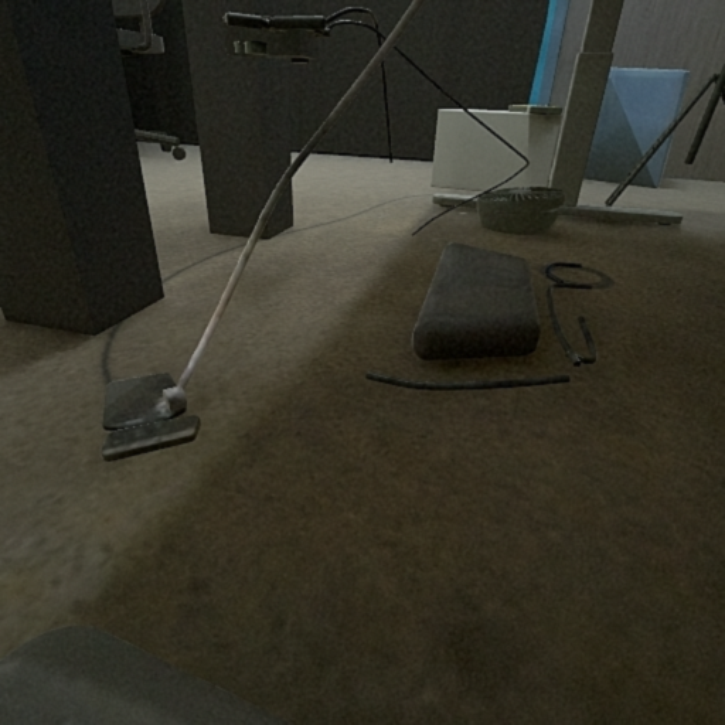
**quick q: the dark grey slab near (x=463, y=290) under 1.6 meters from the cam? True or false?**
True

**Give the depth of the spot at (x=418, y=235) relative to the camera. No need to be exact.**
1.10 meters

**what's the real distance the dark grey slab near (x=463, y=290) to the spot at (x=571, y=249)
No need to be exact.**
0.53 meters

**Depth of the spot at (x=190, y=14) from the viewer? No need to be exact.**
0.85 meters

**What's the range from the camera to the spot at (x=125, y=323)? No need to be exact.**
0.63 meters

**which one is more distant the spot at (x=119, y=377) or the spot at (x=259, y=51)**
The spot at (x=259, y=51)

